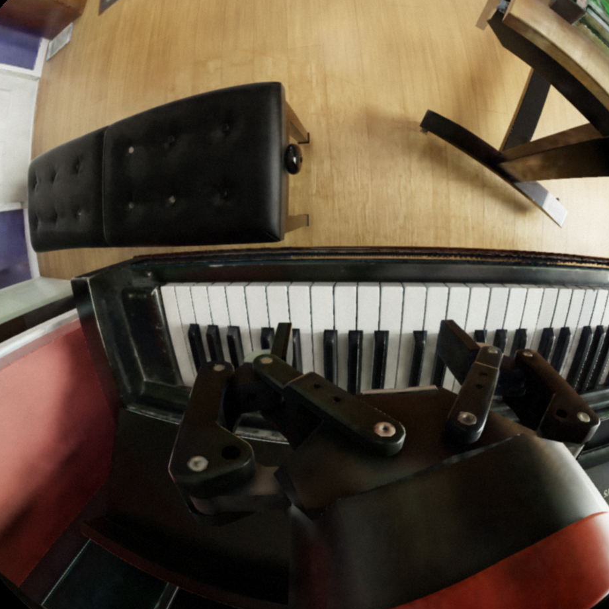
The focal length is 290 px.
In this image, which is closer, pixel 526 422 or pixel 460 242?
pixel 526 422

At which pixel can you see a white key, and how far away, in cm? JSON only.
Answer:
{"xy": [200, 290], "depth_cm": 32.2}

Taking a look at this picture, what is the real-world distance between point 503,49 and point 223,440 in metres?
1.411

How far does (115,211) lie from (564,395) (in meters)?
0.823

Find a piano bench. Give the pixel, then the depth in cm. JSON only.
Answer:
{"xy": [221, 192], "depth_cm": 55.0}

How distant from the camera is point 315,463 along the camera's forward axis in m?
0.069

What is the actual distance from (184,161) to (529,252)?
649 millimetres

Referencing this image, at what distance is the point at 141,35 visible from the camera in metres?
0.846

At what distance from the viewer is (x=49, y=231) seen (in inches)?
26.18

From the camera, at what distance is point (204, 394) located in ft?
0.304

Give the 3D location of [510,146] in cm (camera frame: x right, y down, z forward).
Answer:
(64.5, -49.0, 65.8)

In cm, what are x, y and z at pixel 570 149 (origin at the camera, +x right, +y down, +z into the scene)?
(51.6, -29.6, 33.9)

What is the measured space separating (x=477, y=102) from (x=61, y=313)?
195.9 cm

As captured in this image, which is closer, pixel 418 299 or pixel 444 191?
pixel 418 299

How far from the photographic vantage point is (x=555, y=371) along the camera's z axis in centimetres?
9.1

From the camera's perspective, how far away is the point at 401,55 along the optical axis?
2.445 feet

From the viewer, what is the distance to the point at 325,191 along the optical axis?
0.966 meters

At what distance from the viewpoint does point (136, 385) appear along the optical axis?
1.209 ft

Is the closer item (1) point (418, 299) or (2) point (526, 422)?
(2) point (526, 422)
